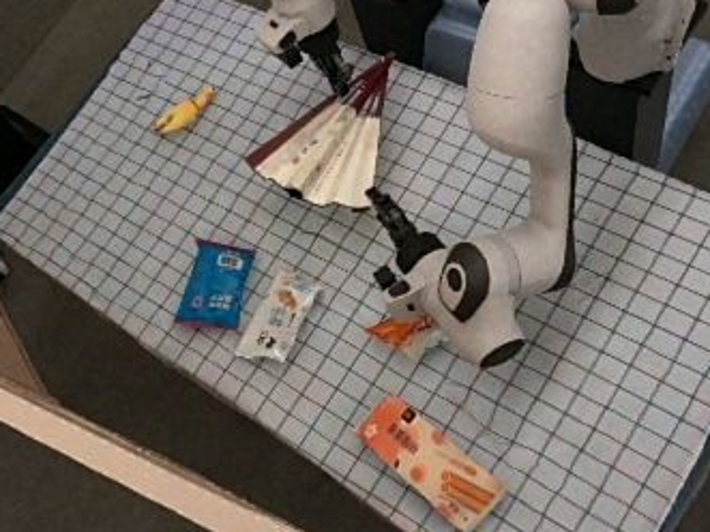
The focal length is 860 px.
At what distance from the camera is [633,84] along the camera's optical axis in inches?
59.61

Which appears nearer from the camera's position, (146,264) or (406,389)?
(406,389)

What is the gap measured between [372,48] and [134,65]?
1.754ft

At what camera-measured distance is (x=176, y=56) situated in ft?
5.93

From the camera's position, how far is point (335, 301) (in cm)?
149.0

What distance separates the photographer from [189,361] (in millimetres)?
1504

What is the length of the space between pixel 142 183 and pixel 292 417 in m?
0.59

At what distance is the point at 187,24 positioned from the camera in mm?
1839

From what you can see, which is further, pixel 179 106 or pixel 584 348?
pixel 179 106

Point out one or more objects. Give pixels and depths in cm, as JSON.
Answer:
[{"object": "folding paper fan", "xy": [337, 159], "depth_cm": 144.0}, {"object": "orange snack box", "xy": [447, 473], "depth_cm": 128.6}, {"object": "white snack bag", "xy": [277, 327], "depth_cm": 146.1}, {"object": "blue snack bag", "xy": [219, 292], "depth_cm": 151.7}]

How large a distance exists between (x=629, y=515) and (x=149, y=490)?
99.7 cm

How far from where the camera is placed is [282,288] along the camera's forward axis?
1.49 metres

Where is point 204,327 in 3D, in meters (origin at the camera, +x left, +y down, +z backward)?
(0.266, 0.107, -1.503)

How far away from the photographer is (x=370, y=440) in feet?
4.36

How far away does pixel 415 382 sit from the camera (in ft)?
4.61

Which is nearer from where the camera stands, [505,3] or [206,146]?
[505,3]

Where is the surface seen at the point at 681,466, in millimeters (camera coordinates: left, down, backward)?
(-460, 284, -1271)

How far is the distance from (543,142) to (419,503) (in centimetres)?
59.9
